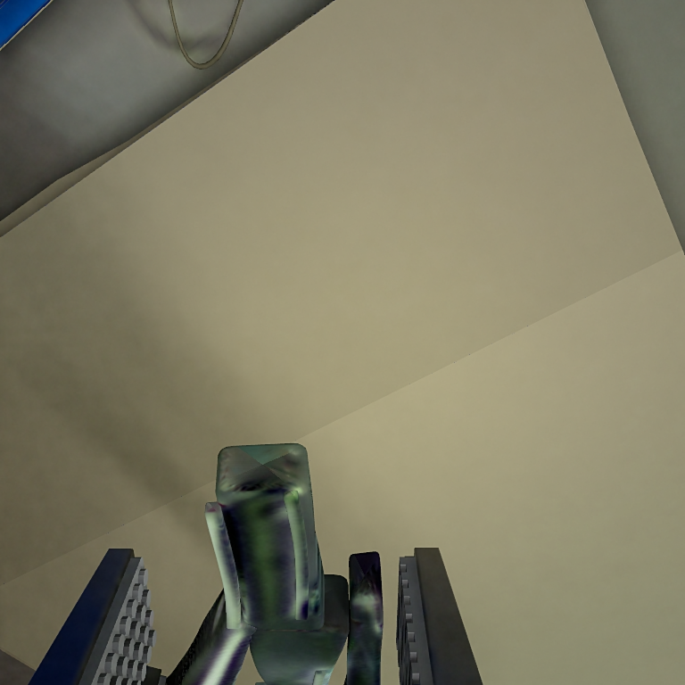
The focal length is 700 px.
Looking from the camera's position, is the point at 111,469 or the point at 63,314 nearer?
the point at 63,314

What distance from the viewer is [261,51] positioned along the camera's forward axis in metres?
0.216

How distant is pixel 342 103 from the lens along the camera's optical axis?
0.722ft

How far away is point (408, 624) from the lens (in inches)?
4.64

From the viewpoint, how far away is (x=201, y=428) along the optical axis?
0.976 feet

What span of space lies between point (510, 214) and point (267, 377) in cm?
11.4

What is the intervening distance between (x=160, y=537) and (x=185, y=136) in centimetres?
19.9

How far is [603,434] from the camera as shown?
0.988 feet

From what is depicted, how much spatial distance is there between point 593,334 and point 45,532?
266 mm

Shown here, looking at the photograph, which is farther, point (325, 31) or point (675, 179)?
point (675, 179)

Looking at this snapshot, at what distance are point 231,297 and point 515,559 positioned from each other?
0.200 m

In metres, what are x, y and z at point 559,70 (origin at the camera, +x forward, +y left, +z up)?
(0.215, -0.067, 0.084)

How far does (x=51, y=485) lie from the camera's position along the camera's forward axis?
1.038 ft

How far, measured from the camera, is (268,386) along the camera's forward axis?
0.934 ft

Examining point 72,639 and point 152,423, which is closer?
point 72,639

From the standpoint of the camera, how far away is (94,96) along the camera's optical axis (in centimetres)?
23.0

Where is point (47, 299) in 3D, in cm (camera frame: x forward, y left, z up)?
(26.0, 11.0, 1.6)
